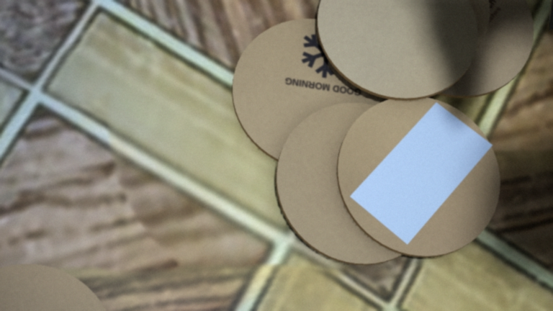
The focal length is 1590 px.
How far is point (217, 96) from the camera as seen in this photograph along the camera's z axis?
51.4 centimetres

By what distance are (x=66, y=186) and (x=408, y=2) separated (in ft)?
0.422

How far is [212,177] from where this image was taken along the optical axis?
0.504m

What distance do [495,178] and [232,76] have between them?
0.091m

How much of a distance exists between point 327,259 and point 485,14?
103 millimetres

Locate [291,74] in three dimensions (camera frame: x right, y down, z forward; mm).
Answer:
(5, -26, 518)

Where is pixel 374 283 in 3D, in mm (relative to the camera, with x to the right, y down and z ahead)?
(31, 40, 497)

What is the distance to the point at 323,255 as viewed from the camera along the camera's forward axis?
1.629 feet

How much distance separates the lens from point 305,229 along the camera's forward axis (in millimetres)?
496

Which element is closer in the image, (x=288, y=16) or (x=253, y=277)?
(x=253, y=277)

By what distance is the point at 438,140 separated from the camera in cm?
51.1

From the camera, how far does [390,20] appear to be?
52.3 centimetres

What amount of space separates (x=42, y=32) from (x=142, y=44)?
0.108ft

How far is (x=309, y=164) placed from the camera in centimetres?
50.3

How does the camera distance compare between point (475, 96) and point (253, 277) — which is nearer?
point (253, 277)

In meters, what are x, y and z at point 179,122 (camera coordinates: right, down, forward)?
(-0.031, -0.011, 0.509)

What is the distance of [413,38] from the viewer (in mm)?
521

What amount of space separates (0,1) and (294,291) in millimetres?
135

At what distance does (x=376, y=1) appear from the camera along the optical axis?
1.722 ft

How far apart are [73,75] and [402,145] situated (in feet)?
0.355
